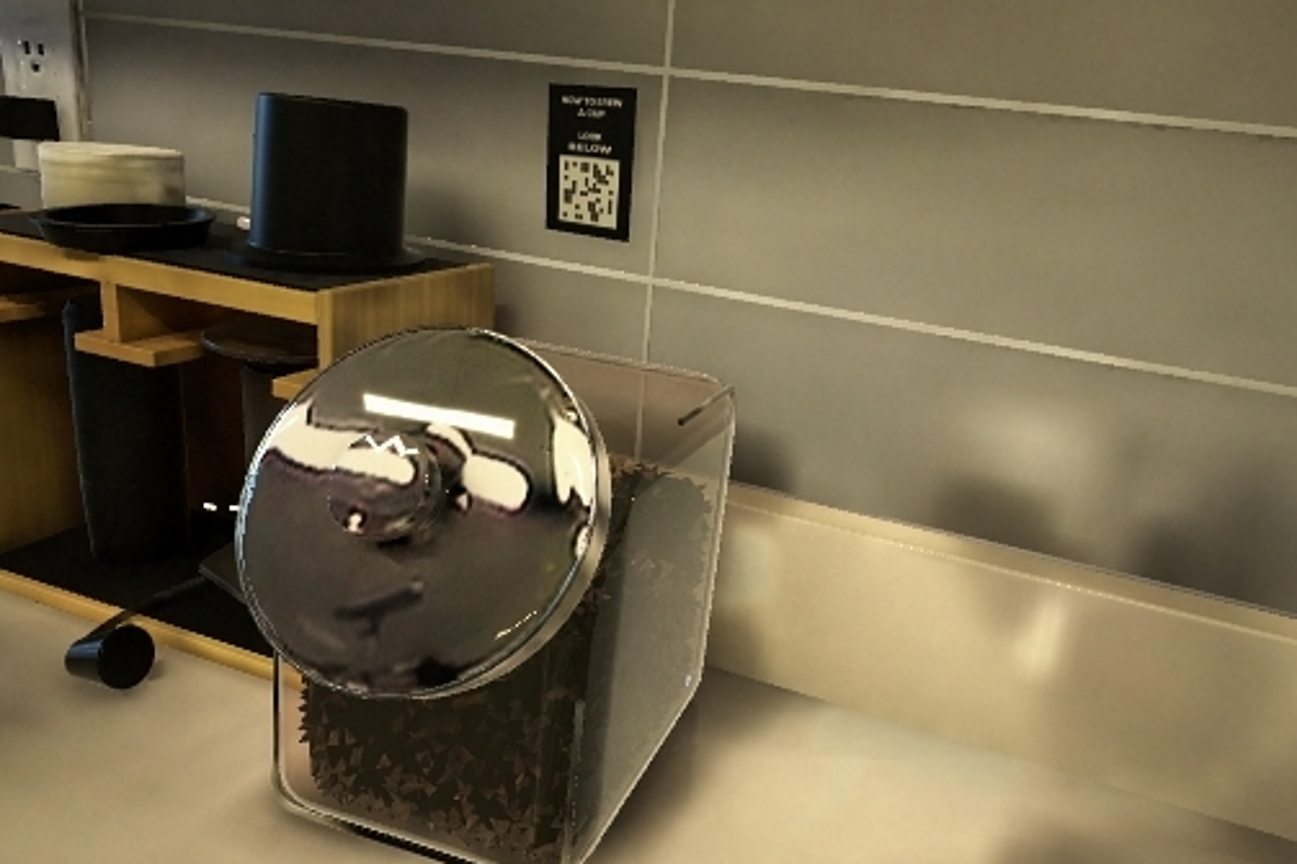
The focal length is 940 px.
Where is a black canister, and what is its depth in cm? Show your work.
Pixel: (351, 223)
Edge pixels: (323, 275), (340, 100)
Span in the image = sqrt((340 - 323)^2 + (275 - 100)^2) = 176 px
Physical span ≈ 7.8 cm
Distance from the camera = focal length * physical span / span in the image = 940 * 7.8 / 176 = 41.7 cm
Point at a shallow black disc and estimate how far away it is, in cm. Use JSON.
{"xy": [55, 225], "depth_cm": 41.7}
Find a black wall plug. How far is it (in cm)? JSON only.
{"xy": [34, 112], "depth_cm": 59.3}
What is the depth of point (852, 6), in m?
0.429
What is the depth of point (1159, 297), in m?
0.413
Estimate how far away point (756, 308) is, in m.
0.479
